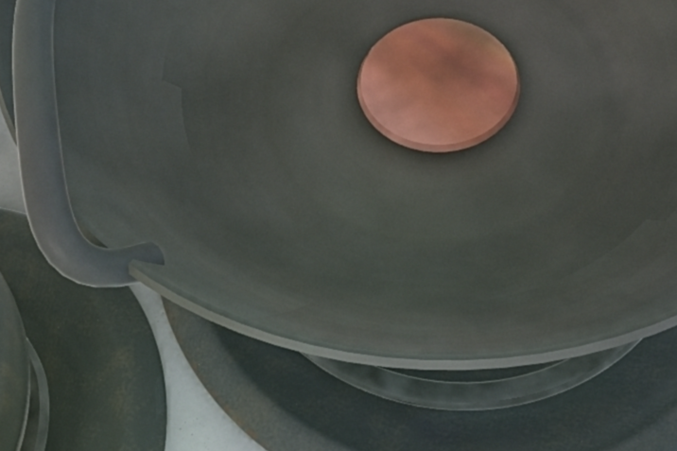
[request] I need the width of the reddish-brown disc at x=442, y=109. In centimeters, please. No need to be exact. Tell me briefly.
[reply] The true width of the reddish-brown disc at x=442, y=109 is 6 cm.
